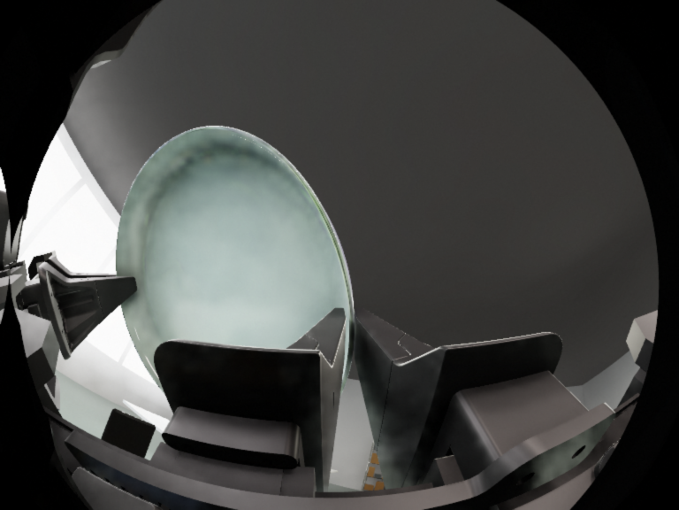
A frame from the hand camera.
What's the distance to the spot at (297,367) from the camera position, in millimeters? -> It's about 36mm away.
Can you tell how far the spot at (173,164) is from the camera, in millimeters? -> Roughly 139mm.
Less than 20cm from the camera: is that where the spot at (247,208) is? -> Yes.
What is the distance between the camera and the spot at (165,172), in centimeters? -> It's roughly 14.2cm from the lens.
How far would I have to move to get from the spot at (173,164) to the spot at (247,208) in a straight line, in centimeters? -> That's roughly 6.6cm.
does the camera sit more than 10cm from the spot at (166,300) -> Yes.
